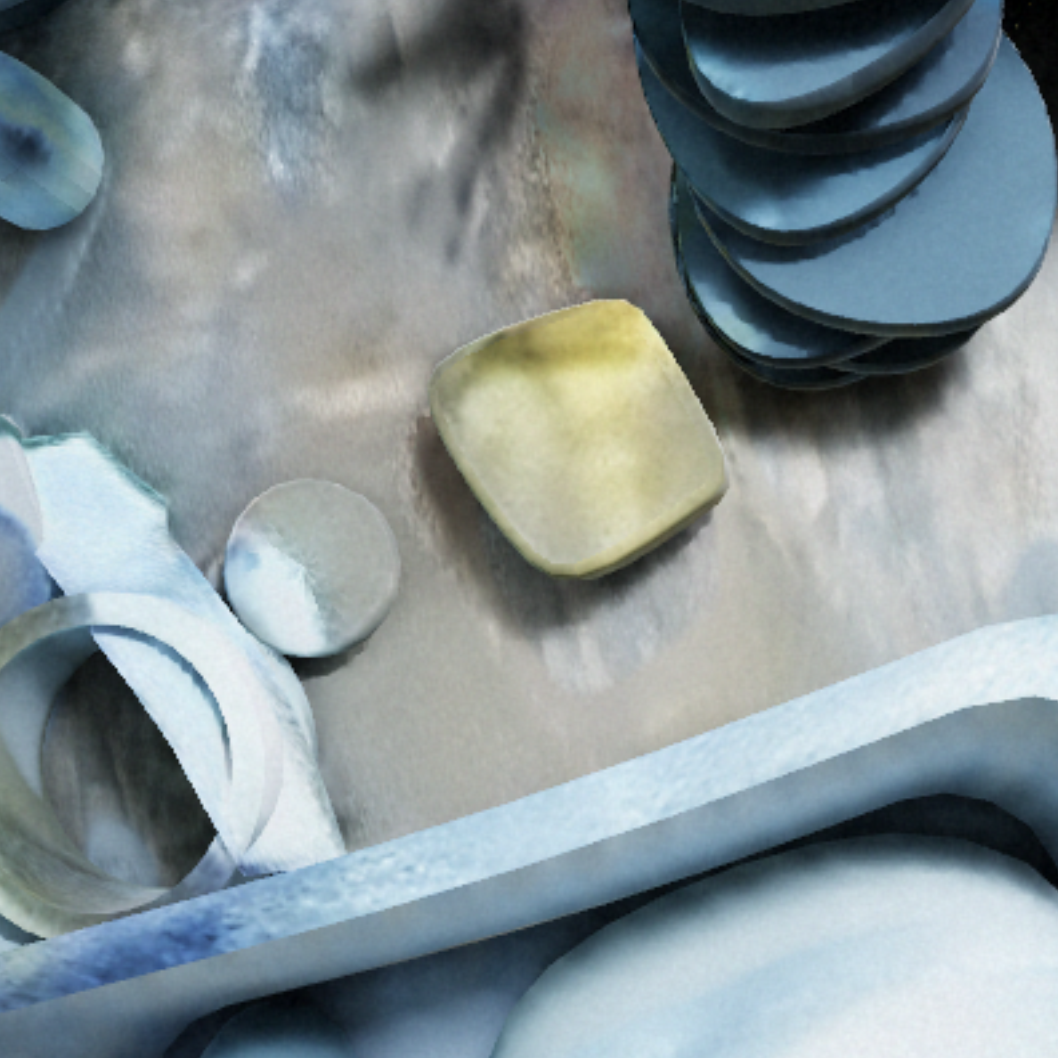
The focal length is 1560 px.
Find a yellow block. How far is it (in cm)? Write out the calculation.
Pixel: (549, 396)
Edges: (512, 326), (650, 550)
Size in pixels = √((650 − 512)² + (550 − 326)²) = 263 px
Physical size ≈ 7.4 cm
Distance = focal length × physical size ÷ size in pixels = 1560 × 7.4 ÷ 263 = 43.9 cm
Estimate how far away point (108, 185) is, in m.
0.52
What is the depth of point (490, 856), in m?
0.35
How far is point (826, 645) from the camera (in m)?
0.44
